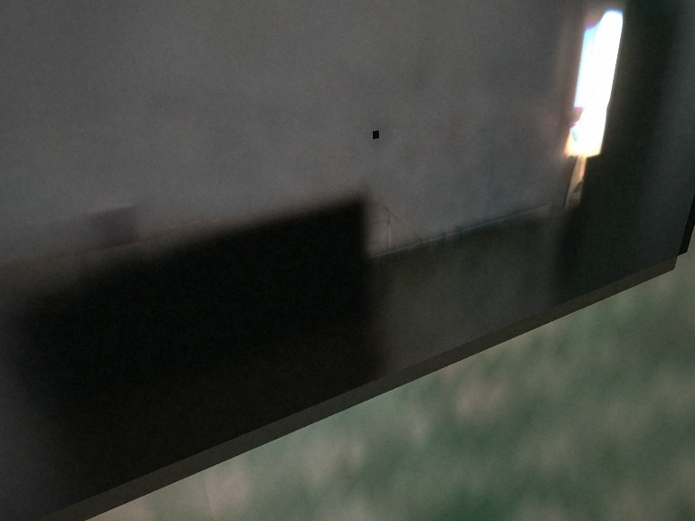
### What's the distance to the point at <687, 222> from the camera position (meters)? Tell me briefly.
Somewhere near 3.25m.

